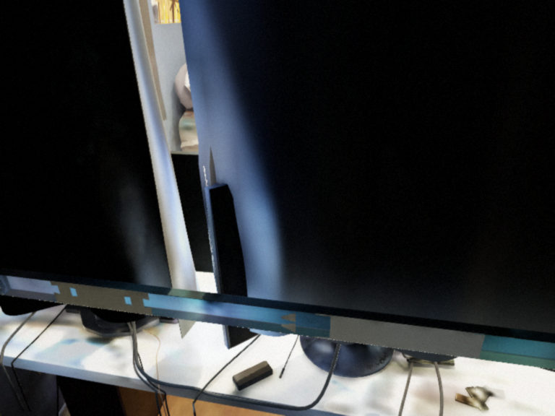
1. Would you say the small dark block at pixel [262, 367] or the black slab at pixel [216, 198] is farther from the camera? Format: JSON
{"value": "small dark block"}
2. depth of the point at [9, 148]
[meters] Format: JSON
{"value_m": 0.73}
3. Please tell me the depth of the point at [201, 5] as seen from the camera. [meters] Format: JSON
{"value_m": 0.53}
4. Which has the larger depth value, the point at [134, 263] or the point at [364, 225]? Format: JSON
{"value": "point at [134, 263]"}
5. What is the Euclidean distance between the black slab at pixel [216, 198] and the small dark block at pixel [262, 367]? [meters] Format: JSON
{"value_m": 0.41}
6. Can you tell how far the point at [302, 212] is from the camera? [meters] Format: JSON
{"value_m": 0.64}
